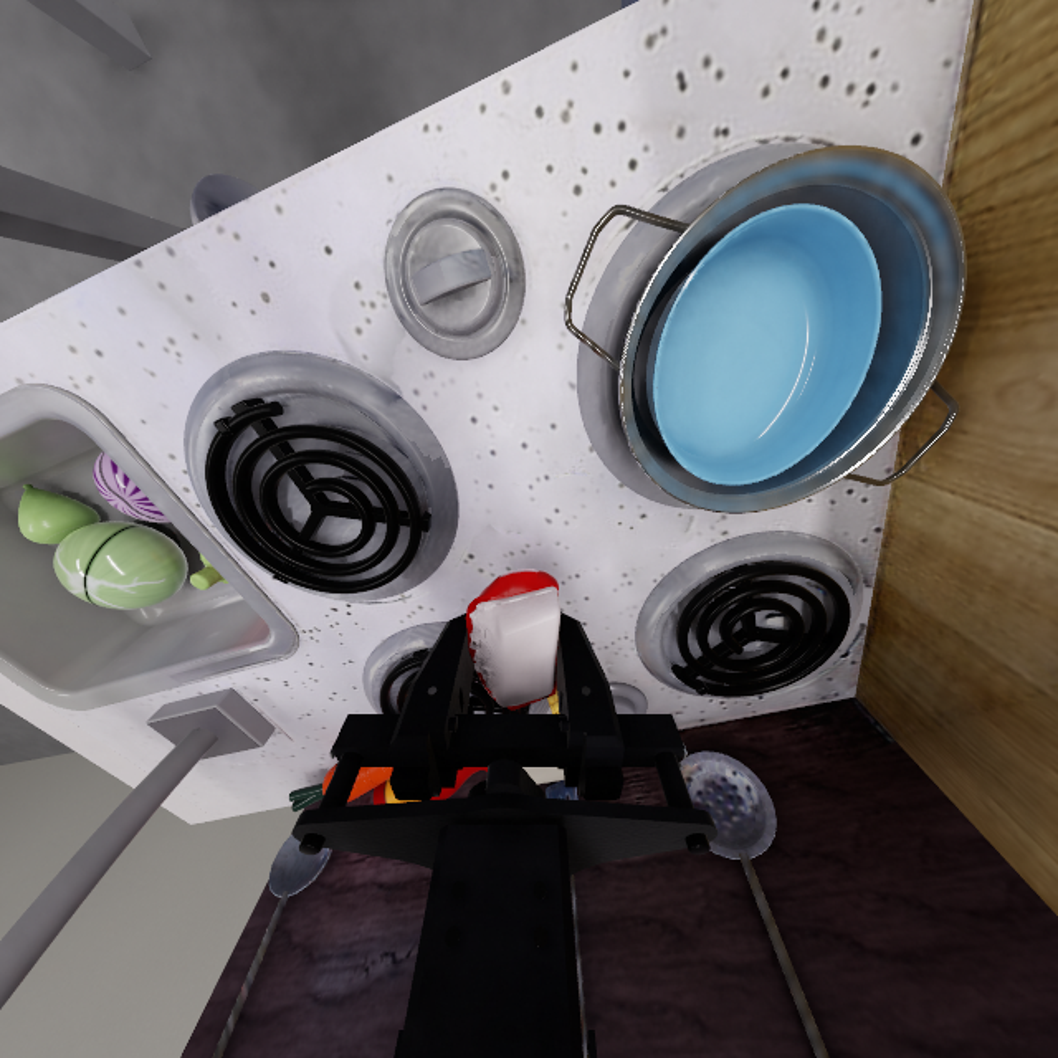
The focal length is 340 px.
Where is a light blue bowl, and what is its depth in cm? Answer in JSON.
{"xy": [754, 364], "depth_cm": 13.2}
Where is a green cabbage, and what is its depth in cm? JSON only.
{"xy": [133, 561], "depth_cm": 23.7}
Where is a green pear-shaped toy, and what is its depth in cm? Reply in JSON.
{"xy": [43, 511], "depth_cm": 23.7}
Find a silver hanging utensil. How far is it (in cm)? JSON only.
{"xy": [306, 867], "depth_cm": 27.4}
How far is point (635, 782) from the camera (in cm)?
25.2
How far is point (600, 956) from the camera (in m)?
0.19
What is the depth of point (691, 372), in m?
0.13
